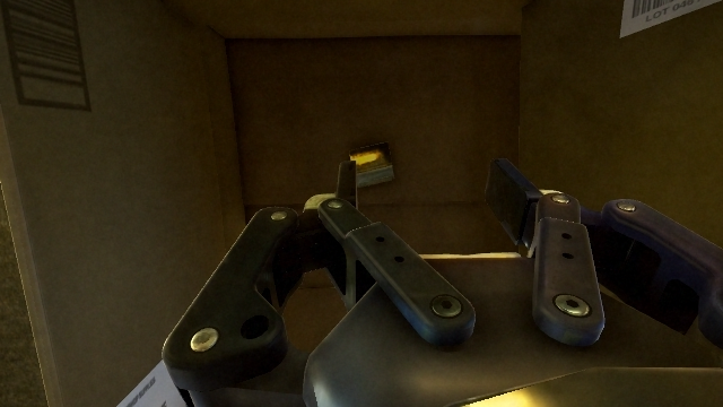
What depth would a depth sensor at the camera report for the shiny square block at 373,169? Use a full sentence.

The shiny square block at 373,169 appears at a camera distance of 383 millimeters.

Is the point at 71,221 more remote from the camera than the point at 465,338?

yes

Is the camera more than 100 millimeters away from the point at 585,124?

yes

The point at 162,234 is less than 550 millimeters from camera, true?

yes

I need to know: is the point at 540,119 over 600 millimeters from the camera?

no

